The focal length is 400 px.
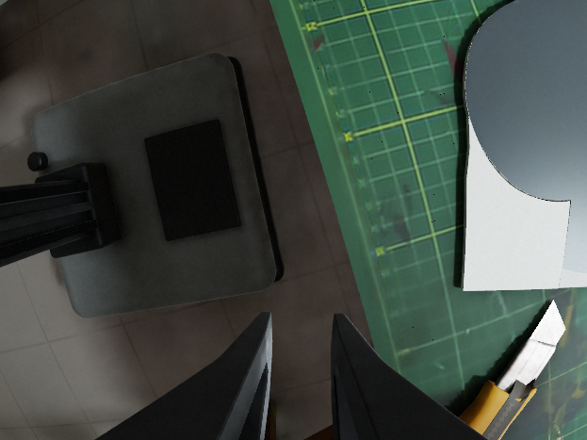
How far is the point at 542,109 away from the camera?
5.86 inches

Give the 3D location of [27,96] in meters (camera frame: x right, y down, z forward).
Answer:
(-0.727, -0.338, 0.892)

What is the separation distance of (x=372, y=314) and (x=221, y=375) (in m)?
0.110

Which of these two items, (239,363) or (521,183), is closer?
(239,363)

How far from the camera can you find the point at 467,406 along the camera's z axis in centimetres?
17.4

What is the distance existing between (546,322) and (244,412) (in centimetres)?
16.2

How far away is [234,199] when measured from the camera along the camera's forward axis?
71.0 cm

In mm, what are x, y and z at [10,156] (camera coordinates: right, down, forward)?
(-790, -177, 916)

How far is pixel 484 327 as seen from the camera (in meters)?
0.168

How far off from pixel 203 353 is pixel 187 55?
0.735m

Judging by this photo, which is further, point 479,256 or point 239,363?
point 479,256

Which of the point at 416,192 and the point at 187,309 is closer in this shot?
the point at 416,192

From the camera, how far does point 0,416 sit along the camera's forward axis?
3.439 feet

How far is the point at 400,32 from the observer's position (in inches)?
5.98

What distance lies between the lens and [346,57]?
0.507 feet

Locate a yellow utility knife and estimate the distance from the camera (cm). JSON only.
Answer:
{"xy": [527, 361], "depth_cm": 16.3}

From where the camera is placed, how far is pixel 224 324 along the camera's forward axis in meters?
0.950

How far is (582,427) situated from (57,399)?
1316mm
